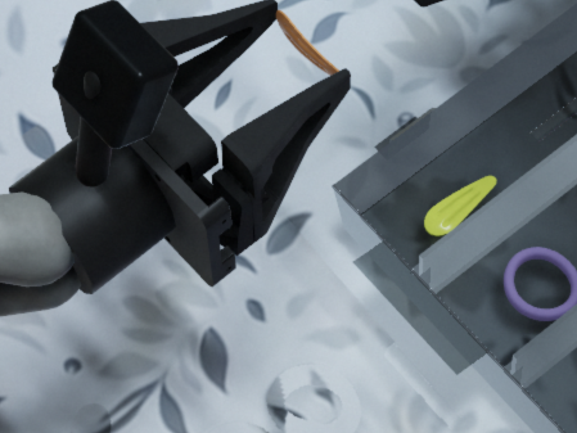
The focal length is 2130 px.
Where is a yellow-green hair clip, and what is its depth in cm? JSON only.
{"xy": [445, 212], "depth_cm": 108.5}
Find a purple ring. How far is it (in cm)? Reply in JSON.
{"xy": [573, 273], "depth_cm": 106.3}
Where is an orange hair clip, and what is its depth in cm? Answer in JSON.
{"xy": [320, 61], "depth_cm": 93.7}
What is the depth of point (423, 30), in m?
1.145
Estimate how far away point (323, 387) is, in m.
1.055
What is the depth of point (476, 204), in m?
1.087
